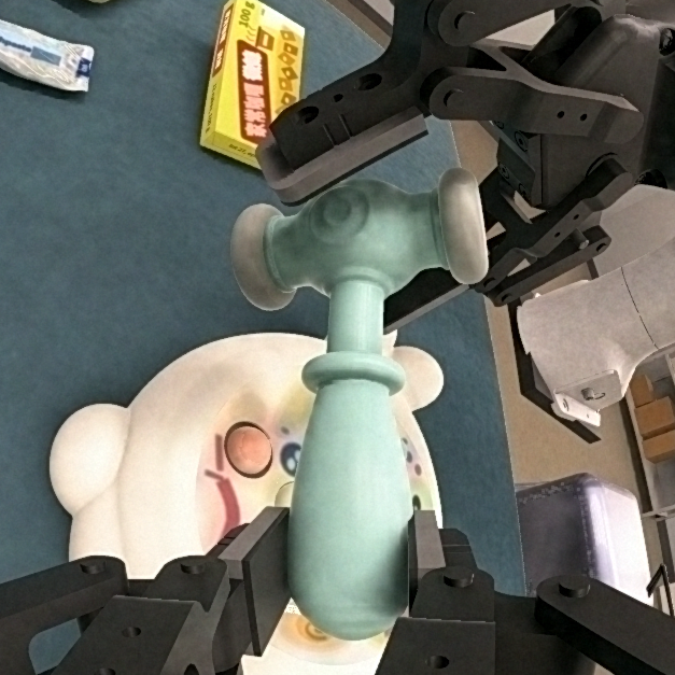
> Depth-wise, the point at (186, 572) or the green toy hammer @ (354, 521): which comes first? Answer in a sentence.
Between the point at (186, 572) and the green toy hammer @ (354, 521), the one that comes first in depth is the point at (186, 572).
> Which of these two is further from the camera: the point at (238, 660), the point at (186, 155)? Answer in a sentence.
Between the point at (238, 660) and the point at (186, 155), the greater distance from the camera belongs to the point at (186, 155).
> What is the range offset of the point at (584, 193) behind the point at (342, 596) (mm)? Answer in a sentence.
With the point at (342, 596) set to zero depth, the point at (584, 193) sits at 47 mm.
> the depth at the point at (144, 184) (mm)? Answer in a sentence.
From where the picture was taken, the point at (144, 184) is about 283 mm away.
> Quick sanity check: the point at (452, 24) more than 50 mm out from the camera? Return a boolean.
True
